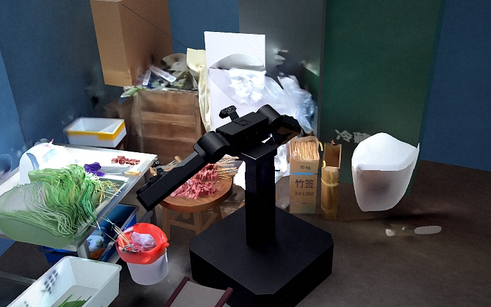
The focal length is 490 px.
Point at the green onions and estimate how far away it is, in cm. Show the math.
Position in the image: (32, 206)
Edge pixels: (2, 194), (96, 212)
Apparent span = sqrt((96 - 2)^2 + (212 - 194)^2) = 96 px
Real span ≈ 43.0 cm
Depth = focal length * real span / apparent span = 490 * 43.0 / 96 = 219.5 cm
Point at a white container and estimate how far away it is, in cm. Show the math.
Position in the image: (383, 174)
Edge pixels: (369, 210), (391, 135)
Apparent span = sqrt((391 - 369)^2 + (210 - 135)^2) = 78 px
Real span ≈ 51.9 cm
Depth = focal length * real span / apparent span = 490 * 51.9 / 78 = 326.0 cm
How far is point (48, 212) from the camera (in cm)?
223.7
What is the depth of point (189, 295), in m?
2.309
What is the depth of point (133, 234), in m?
2.658
